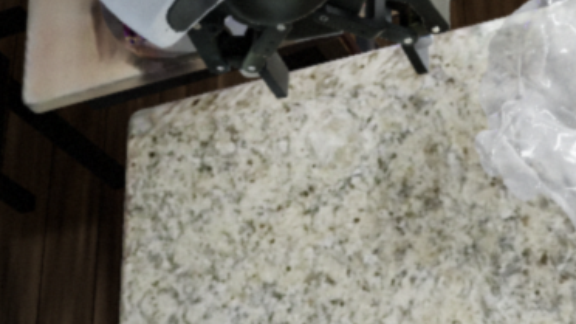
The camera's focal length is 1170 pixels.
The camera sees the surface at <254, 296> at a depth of 41.7 in.
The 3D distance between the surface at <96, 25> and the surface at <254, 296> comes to 17.9 in.
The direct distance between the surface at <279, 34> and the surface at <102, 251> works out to 67.0 in.
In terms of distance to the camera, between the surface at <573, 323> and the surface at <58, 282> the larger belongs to the surface at <58, 282>.
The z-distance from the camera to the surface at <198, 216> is 44.2 in.
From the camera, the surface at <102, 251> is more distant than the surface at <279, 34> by 64.7 in.
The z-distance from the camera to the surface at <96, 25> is 53.6 in.
